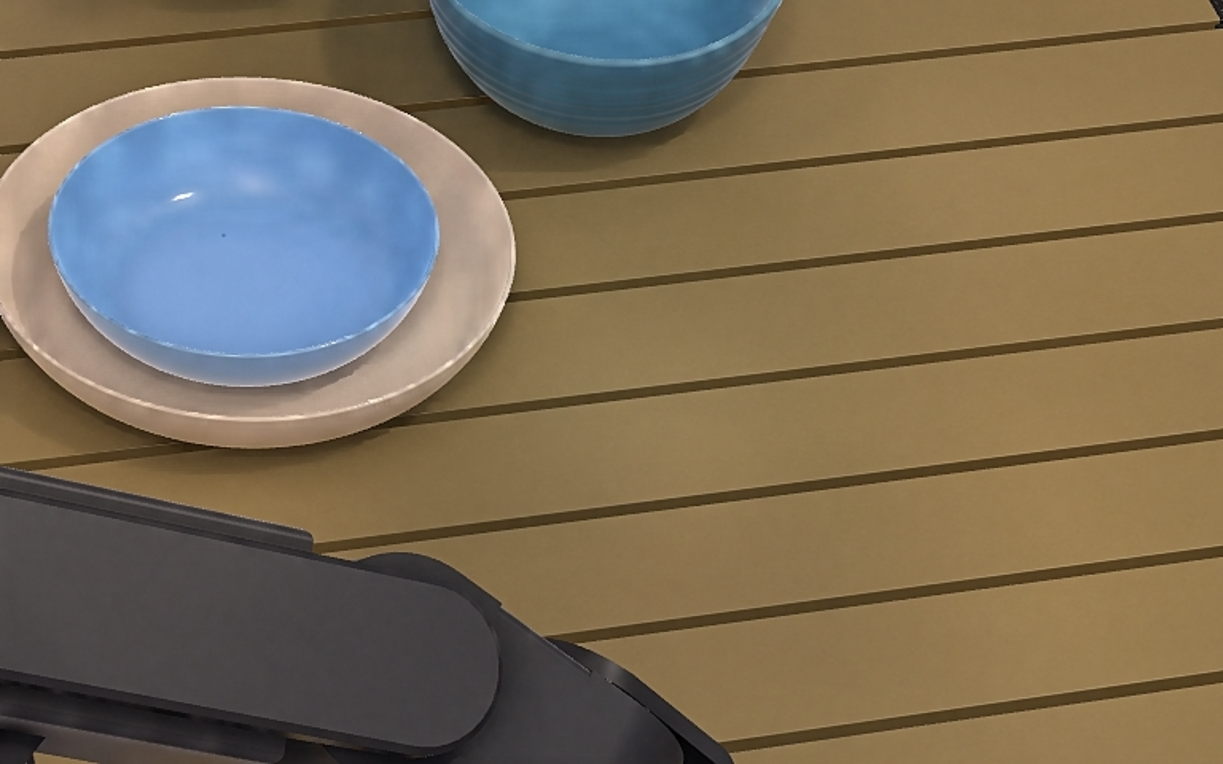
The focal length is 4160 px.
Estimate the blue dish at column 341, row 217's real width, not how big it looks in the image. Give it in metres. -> The real width of the blue dish at column 341, row 217 is roughly 0.13 m.
